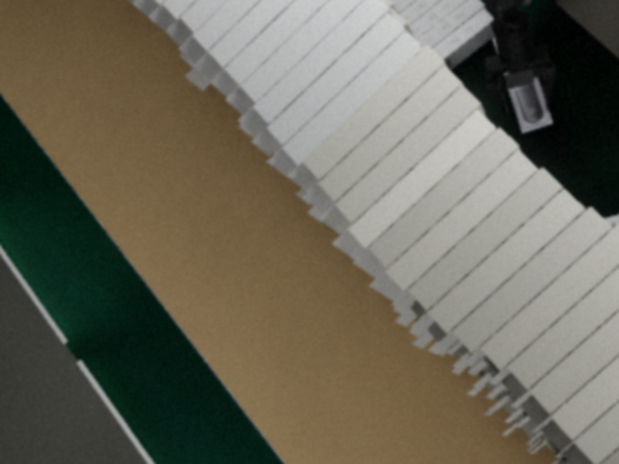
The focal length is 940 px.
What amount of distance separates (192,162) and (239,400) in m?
0.335

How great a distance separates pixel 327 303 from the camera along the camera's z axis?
3.956ft

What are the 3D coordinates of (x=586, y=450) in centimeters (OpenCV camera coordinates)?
(25.1, 19.8, 85.3)

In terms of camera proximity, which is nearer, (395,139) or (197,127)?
(395,139)

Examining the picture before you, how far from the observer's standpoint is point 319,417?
1179 millimetres

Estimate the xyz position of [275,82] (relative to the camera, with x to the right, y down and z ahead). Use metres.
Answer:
(-0.037, -0.162, 1.022)

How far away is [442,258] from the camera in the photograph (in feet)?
3.050

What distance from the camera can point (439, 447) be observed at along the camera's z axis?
44.42 inches

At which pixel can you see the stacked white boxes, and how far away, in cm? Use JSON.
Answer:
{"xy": [313, 72], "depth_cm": 101.1}

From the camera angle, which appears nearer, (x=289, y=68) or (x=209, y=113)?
(x=289, y=68)

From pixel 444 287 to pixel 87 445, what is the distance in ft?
6.306

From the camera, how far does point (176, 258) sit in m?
1.283

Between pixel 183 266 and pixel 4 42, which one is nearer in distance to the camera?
pixel 183 266

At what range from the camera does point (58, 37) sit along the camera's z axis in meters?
1.416

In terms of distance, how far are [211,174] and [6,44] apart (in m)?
0.419

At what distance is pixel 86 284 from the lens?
73.04 inches

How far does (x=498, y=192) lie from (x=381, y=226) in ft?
0.395

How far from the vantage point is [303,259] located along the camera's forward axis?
1.228 m
